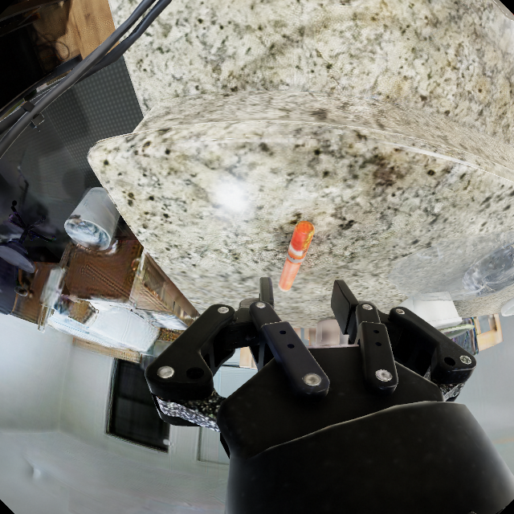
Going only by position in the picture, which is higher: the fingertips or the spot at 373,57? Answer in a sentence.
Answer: In the picture, the spot at 373,57 appears higher than the fingertips.
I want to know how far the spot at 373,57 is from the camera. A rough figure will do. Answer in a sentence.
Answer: The depth is 16 cm.
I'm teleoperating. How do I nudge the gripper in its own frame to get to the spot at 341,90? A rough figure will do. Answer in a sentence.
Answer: In the gripper's frame, the offset from the fingertips to the spot at 341,90 is 6 cm to the right, 18 cm up and 9 cm forward.
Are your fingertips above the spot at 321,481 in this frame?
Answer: Yes.
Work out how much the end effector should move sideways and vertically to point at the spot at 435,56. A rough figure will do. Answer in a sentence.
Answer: Shift it 15 cm to the right and 23 cm up.
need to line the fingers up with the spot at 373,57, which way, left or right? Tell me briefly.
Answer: Confirmed: right.
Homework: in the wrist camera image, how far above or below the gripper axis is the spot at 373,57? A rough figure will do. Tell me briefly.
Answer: Around 21 cm up, I think.
